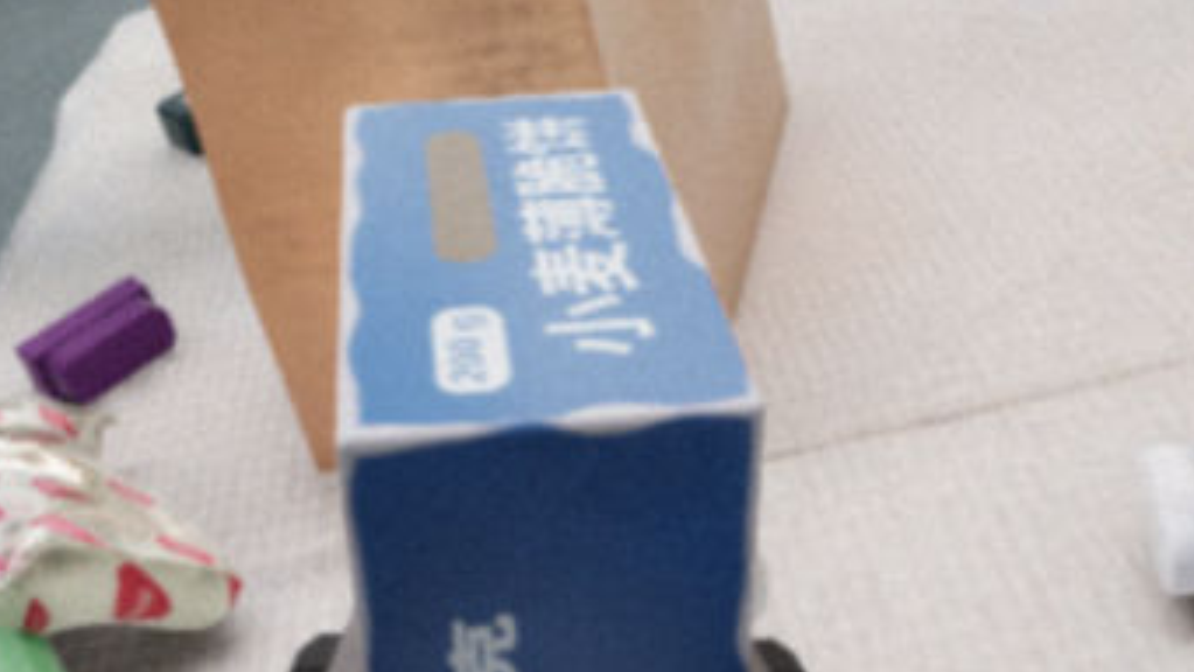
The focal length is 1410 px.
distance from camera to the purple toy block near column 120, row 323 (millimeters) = 641
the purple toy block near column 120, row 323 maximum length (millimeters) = 65
